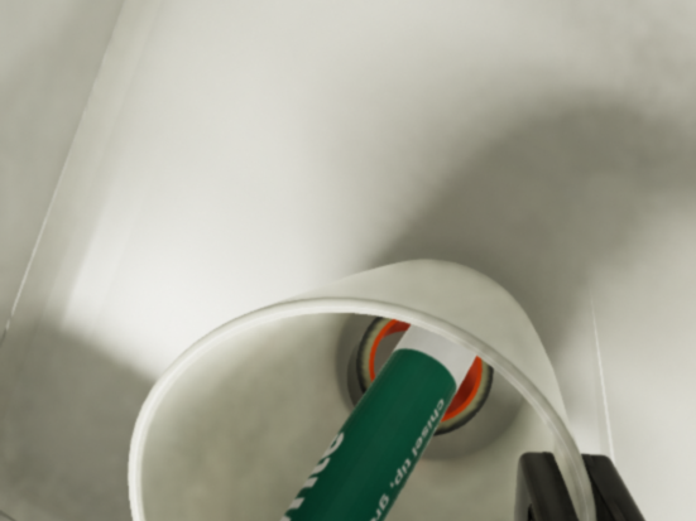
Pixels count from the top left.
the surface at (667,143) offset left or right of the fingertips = 3.7 centimetres to the right
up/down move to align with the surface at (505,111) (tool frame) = 7.5 centimetres up
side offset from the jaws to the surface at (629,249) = 2.9 centimetres to the right
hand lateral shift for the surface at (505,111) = 0.6 centimetres to the left
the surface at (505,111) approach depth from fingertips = 8.2 centimetres
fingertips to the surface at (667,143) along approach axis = 7.6 centimetres
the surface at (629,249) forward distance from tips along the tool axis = 7.8 centimetres
